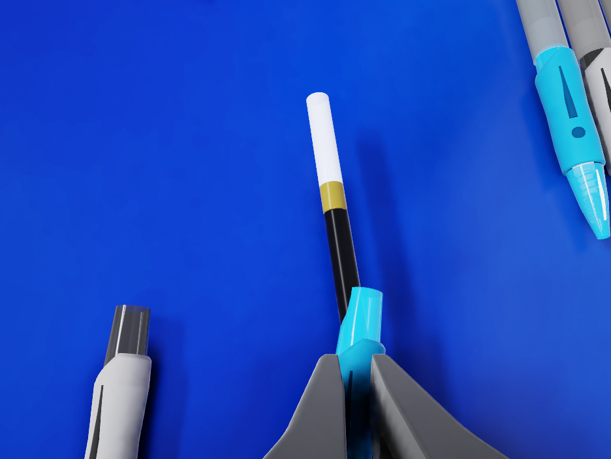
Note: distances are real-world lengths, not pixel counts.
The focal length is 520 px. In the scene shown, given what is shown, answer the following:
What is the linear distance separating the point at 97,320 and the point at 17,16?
102mm

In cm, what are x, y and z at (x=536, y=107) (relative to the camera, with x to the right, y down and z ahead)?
(6.7, -3.6, 15.2)

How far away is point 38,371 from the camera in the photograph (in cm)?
12.5

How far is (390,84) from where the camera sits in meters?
0.154

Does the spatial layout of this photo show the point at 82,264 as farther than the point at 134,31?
No

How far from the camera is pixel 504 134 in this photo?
14.8cm

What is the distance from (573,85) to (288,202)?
0.274 ft

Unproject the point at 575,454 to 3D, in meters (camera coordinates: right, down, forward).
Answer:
(0.062, 0.052, 0.120)

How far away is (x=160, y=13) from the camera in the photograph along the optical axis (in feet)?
0.534

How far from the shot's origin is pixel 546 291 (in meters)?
0.133

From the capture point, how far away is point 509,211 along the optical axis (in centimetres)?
14.0

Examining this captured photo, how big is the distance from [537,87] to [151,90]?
0.367 ft

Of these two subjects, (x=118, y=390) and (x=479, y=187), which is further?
(x=479, y=187)

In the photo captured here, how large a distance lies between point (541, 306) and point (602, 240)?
0.085ft

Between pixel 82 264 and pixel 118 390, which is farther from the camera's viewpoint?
pixel 82 264

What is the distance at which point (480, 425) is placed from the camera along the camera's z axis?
12.2 cm

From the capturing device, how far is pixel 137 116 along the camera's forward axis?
0.492ft

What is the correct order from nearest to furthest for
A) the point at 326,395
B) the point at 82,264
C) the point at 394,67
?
1. the point at 326,395
2. the point at 82,264
3. the point at 394,67

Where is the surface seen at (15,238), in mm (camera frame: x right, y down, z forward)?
(-76, 2, 137)

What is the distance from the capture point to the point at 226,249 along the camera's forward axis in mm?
136

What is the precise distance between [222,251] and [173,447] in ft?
0.157

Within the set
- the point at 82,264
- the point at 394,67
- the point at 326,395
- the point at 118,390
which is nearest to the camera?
the point at 326,395

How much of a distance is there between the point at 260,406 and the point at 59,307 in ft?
0.185
